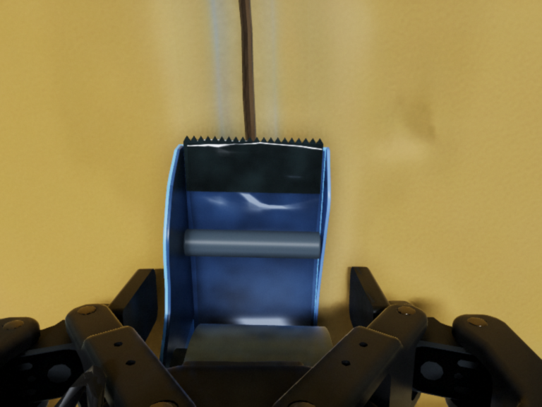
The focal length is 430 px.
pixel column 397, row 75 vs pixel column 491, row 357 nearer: pixel column 491, row 357
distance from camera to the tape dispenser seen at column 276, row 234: 6 inches
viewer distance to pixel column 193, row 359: 5 inches
